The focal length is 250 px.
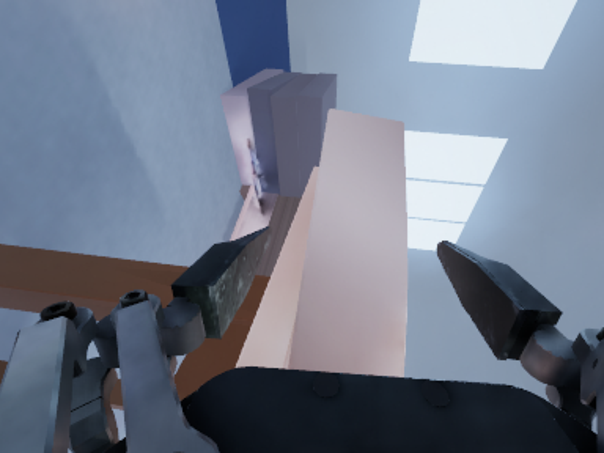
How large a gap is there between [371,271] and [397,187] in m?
0.05

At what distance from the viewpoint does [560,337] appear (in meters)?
0.06

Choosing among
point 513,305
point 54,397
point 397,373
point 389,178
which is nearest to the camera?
point 54,397

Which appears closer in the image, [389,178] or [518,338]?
[518,338]

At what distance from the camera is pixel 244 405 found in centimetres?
4.0

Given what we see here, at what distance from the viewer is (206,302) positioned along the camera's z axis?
77 mm

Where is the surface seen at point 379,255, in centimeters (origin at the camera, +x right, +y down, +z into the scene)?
(4.0, 1.4, 11.5)

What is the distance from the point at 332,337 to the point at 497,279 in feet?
0.23

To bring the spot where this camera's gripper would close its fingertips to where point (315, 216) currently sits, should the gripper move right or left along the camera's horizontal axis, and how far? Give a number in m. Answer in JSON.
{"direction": "left", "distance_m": 0.022}

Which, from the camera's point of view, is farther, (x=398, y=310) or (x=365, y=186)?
(x=365, y=186)

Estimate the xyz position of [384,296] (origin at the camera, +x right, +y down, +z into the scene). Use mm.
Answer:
(40, 33, 109)

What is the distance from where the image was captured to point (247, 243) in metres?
0.10

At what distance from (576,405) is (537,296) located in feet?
0.09

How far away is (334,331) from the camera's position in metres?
0.11

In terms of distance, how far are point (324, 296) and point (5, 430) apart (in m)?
0.09

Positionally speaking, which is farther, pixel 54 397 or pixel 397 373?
pixel 397 373

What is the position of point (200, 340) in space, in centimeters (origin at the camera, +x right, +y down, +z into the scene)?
(-2.7, 3.2, 7.3)

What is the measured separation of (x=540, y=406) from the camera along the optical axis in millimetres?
36

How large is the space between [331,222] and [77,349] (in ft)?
0.31

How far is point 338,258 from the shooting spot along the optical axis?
0.388 feet

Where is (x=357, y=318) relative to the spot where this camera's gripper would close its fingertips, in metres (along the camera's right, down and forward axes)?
(-0.004, 0.038, -0.023)

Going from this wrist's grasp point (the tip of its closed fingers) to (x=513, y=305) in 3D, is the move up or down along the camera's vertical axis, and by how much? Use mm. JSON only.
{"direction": "down", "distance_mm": 20}

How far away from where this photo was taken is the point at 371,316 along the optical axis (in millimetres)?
108

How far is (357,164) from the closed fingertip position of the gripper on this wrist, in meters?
0.04

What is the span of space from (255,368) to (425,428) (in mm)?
29

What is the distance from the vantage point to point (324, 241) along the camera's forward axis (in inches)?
4.80

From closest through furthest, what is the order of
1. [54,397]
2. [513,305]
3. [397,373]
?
[54,397] → [513,305] → [397,373]
